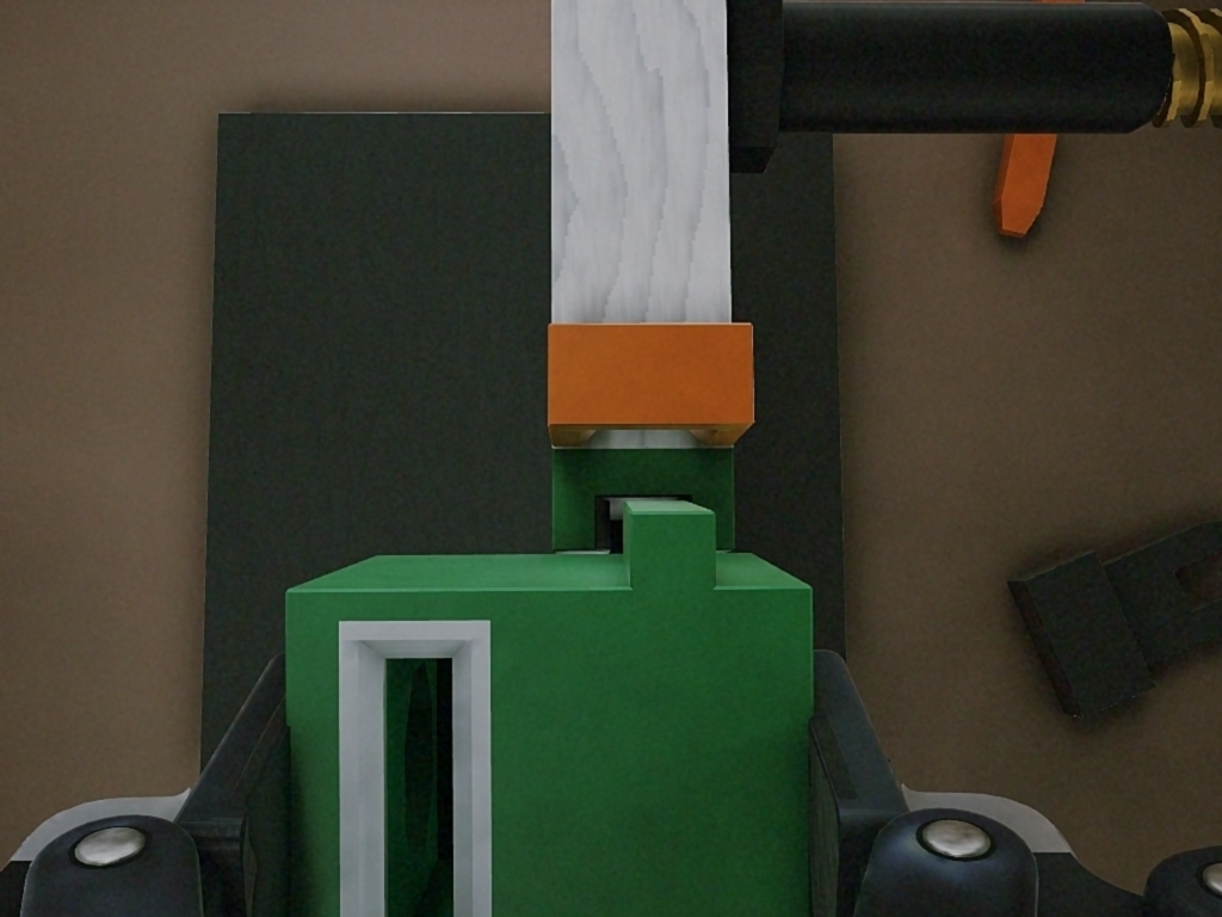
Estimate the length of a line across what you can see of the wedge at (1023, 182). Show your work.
Physical size ≈ 1.4 cm
Edges: (997, 177), (1046, 187)
Size in the image = √((1046 - 997)² + (187 - 177)²) = 50 px
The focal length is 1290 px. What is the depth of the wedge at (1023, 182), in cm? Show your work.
Distance from the camera = focal length · physical size / size in the image = 1290 · 1.4 / 50 = 36.1 cm
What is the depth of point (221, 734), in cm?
33.7
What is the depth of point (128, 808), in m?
0.11
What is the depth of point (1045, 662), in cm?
36.0
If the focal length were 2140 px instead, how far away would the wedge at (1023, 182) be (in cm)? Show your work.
Distance from the camera = focal length · physical size / size in the image = 2140 · 1.4 / 50 = 59.9 cm
